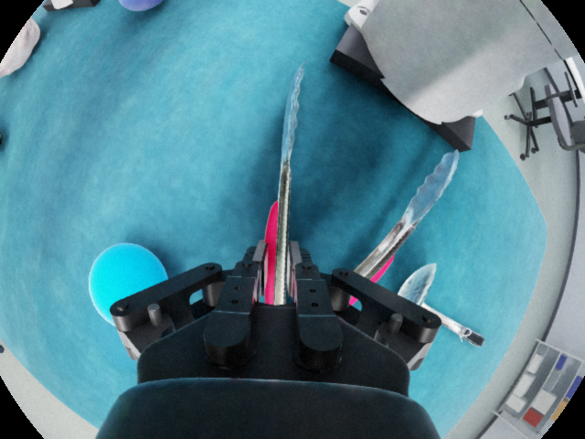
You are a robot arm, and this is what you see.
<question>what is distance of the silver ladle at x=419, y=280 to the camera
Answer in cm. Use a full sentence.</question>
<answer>The camera is separated from the silver ladle at x=419, y=280 by 15.5 cm.</answer>
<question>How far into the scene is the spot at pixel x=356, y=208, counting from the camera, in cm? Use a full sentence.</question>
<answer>Seen from the camera, the spot at pixel x=356, y=208 lies at a depth of 18.6 cm.</answer>
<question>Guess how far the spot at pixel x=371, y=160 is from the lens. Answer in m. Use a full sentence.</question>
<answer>Along the camera's viewing axis, the spot at pixel x=371, y=160 is 0.186 m out.</answer>
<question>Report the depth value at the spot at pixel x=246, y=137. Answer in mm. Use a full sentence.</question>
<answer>The spot at pixel x=246, y=137 appears at a camera distance of 169 mm.</answer>
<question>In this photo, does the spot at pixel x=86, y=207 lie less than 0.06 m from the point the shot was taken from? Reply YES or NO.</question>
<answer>NO.</answer>
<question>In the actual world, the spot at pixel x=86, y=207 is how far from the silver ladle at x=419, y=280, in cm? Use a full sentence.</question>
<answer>The actual distance between the spot at pixel x=86, y=207 and the silver ladle at x=419, y=280 is close to 29.2 cm.</answer>
